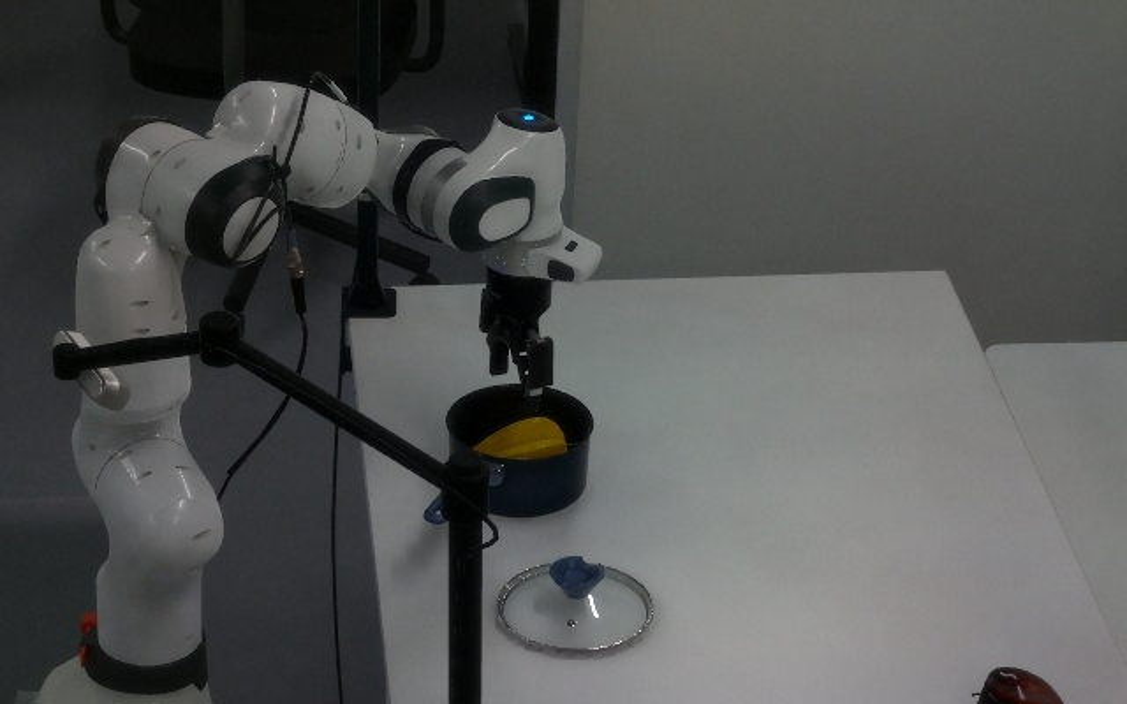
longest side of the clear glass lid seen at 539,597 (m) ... 0.17
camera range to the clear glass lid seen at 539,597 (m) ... 3.43
